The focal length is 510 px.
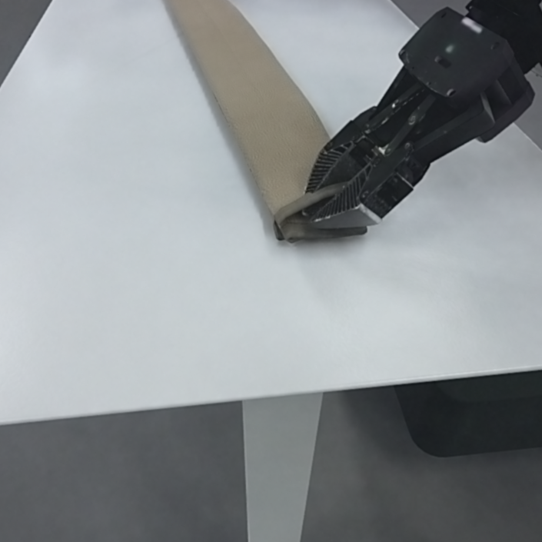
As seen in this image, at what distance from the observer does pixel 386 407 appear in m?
1.195

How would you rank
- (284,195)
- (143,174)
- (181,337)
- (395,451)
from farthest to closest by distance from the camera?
(395,451)
(143,174)
(284,195)
(181,337)

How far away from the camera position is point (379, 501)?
1036 millimetres

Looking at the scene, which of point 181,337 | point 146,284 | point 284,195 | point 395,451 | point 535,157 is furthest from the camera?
point 395,451

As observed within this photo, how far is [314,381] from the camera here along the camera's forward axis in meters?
0.319

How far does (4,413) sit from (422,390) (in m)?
0.774

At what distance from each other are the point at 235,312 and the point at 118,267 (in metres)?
0.104

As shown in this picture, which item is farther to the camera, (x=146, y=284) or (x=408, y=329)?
(x=146, y=284)

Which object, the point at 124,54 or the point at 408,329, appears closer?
the point at 408,329

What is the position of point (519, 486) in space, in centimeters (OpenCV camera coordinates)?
(52.1, 45.2, 105.8)

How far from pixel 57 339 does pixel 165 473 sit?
2.757 feet

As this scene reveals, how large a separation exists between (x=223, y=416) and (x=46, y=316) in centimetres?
88.1

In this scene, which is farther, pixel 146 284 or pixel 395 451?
pixel 395 451

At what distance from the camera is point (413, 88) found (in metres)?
0.368

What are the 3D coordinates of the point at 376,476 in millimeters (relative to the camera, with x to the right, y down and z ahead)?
(225, 438, 1074)

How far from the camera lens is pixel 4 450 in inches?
44.06

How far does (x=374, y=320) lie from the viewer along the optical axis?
0.357m

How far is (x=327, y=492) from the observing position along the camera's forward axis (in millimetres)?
1050

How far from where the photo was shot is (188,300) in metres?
0.369

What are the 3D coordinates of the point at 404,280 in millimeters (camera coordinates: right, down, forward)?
(102, 8, 388)

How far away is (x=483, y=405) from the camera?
33.49 inches

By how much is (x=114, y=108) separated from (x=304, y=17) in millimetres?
417

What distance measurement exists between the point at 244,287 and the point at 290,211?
0.239 ft
